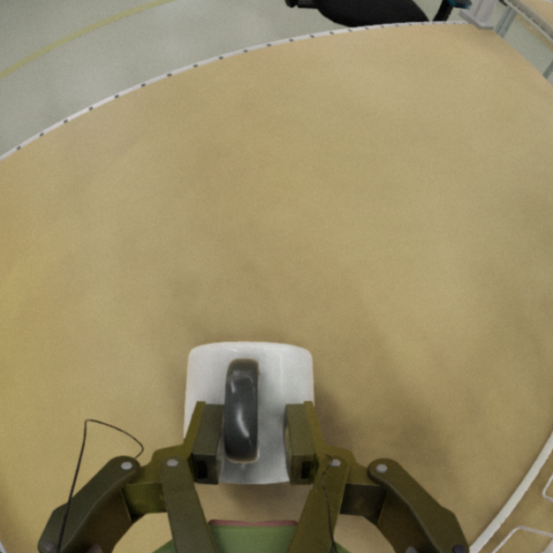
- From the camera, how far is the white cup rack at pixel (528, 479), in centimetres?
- about 23.8 centimetres
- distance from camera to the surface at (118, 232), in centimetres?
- about 30.3 centimetres
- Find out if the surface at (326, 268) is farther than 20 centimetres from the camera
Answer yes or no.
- yes
